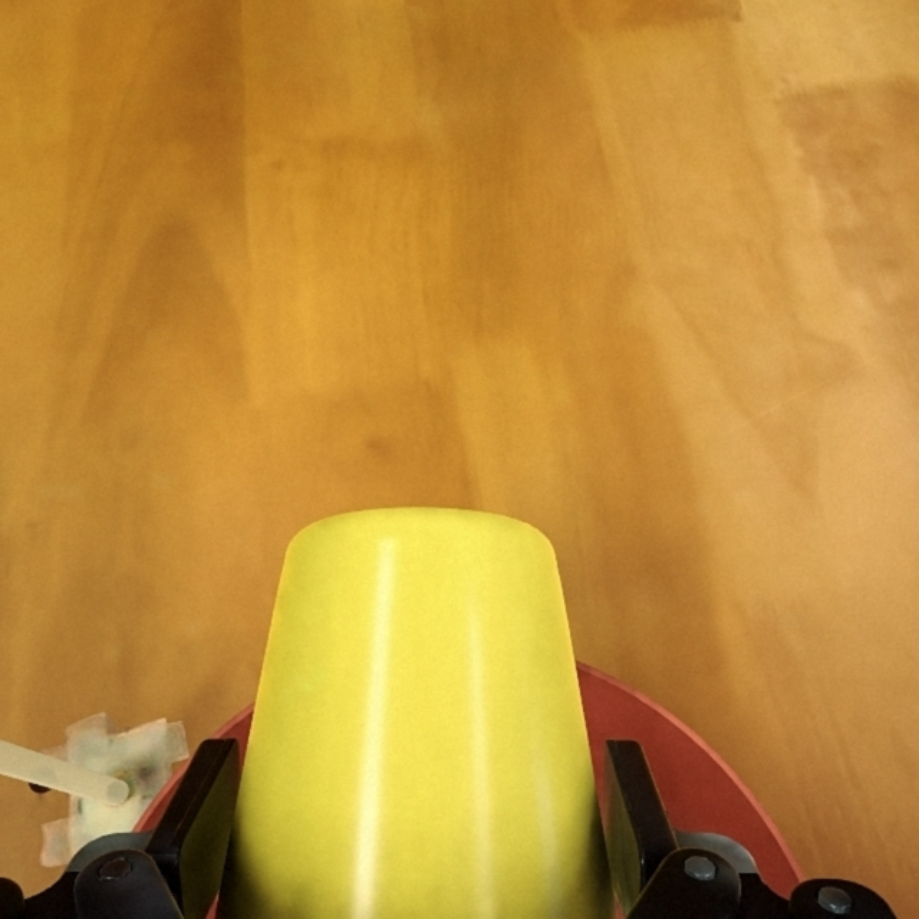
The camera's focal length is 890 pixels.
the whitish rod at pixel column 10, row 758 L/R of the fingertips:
left
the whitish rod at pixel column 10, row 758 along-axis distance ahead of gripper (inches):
1
